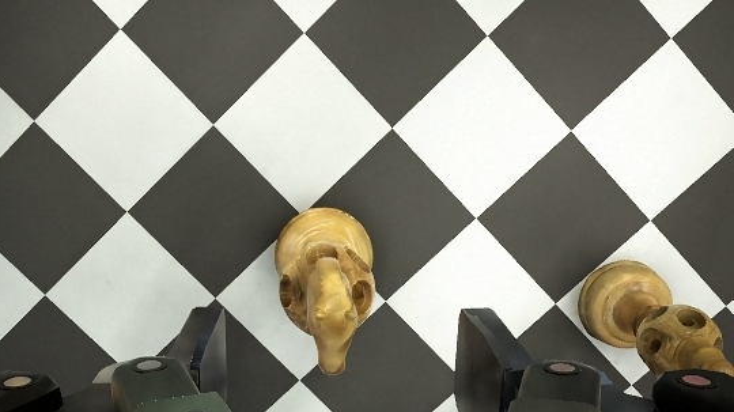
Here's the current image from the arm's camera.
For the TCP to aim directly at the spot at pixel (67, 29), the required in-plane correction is 3.1 inches to the left and 2.8 inches up.
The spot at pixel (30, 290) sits 5.3 inches from the gripper's fingertips.
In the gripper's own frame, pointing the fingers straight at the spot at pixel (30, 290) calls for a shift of 3.8 inches to the left and 0.4 inches down.
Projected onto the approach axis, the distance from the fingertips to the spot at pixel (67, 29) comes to 3.7 inches.
